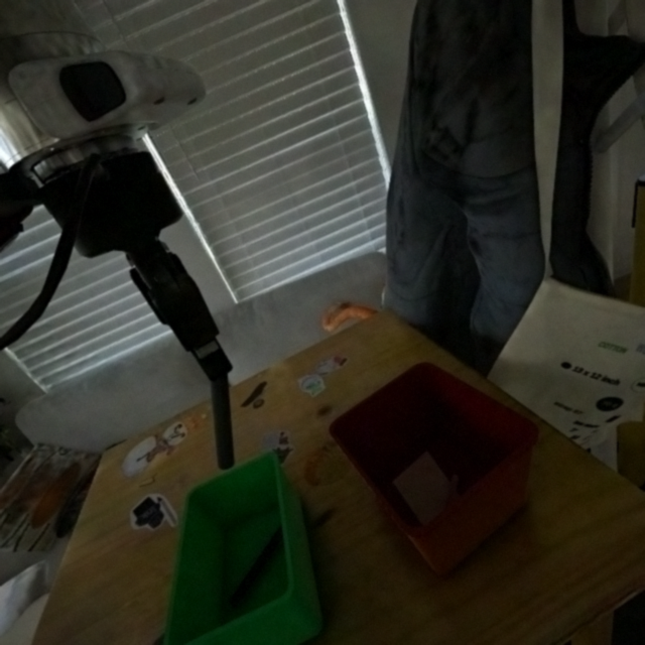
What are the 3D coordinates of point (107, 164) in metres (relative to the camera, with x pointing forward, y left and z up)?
(0.202, 0.127, 0.093)

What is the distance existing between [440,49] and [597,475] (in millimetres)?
469

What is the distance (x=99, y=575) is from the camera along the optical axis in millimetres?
403

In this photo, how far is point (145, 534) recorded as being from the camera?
0.43m

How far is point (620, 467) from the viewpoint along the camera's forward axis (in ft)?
3.40

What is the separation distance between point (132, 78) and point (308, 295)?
1.26m

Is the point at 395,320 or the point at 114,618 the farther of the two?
the point at 395,320

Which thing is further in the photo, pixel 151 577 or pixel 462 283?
pixel 462 283

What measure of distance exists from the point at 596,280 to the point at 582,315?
0.154 ft

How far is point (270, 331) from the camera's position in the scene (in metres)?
1.43

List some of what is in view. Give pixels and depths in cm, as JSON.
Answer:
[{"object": "dark pen", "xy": [269, 552], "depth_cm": 34.1}, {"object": "dark grey marker", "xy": [221, 410], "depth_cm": 30.5}, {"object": "red tub", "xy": [402, 419], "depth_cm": 37.1}, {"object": "patterned cushion", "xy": [45, 470], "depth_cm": 138.6}]

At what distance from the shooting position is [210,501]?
1.216 feet

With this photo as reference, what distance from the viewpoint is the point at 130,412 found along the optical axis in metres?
1.48

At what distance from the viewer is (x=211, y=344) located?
0.27 metres

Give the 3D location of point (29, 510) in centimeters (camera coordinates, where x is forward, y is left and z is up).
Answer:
(123.8, 106.5, -68.4)

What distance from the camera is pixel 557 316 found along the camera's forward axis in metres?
0.42

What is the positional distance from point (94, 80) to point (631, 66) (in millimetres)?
471

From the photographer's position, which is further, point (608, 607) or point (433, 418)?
point (433, 418)
